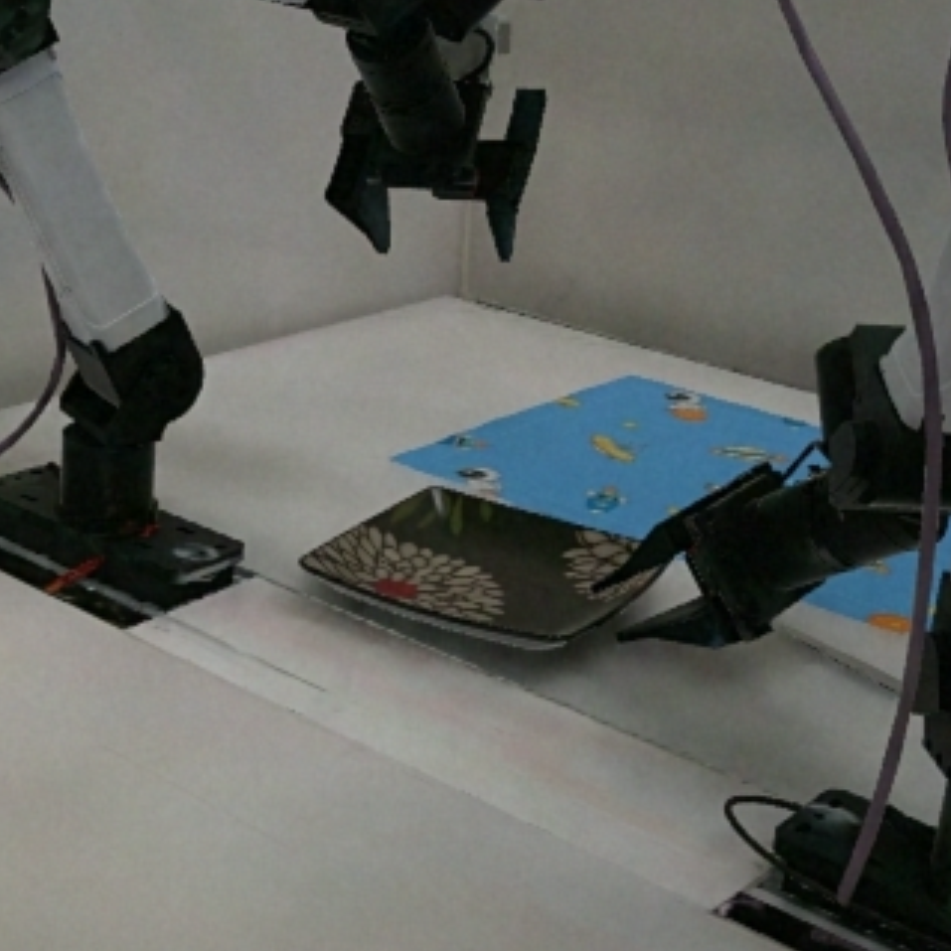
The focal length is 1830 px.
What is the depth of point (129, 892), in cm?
85.0
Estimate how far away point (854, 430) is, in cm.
94.5
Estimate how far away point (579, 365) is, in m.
1.725
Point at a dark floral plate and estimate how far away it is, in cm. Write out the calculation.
Location: (463, 538)
Edge pixels: (343, 530), (628, 606)
Apparent size = sqrt((628 - 343)^2 + (606 - 530)^2) = 295 px
Physical size: about 19.9 cm
Distance from the camera = focal length * physical size / apparent size = 1830 * 19.9 / 295 = 123.4 cm
